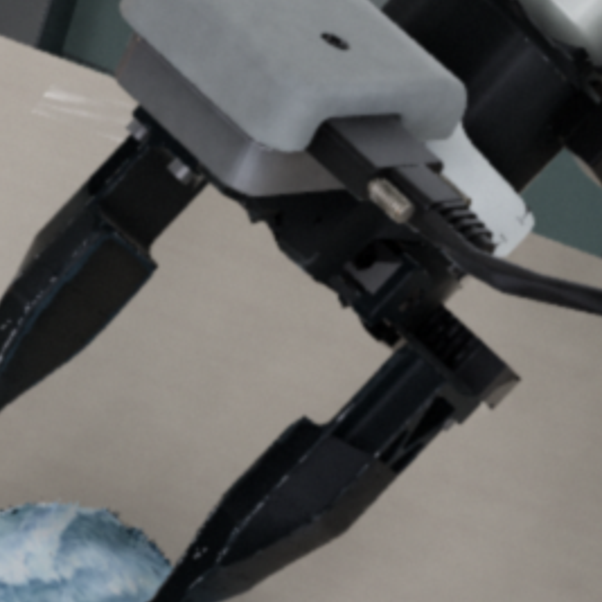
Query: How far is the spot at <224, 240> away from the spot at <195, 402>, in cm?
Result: Just about 5.4 centimeters.
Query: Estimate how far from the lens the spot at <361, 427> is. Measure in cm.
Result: Somewhere near 59.2 centimeters.
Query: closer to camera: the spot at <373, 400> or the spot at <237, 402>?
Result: The spot at <373, 400> is closest.
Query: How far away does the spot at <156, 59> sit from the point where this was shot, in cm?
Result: Roughly 55.5 centimeters from the viewpoint.
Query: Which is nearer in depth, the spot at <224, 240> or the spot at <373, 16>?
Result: It looks like the spot at <373, 16> is nearer.
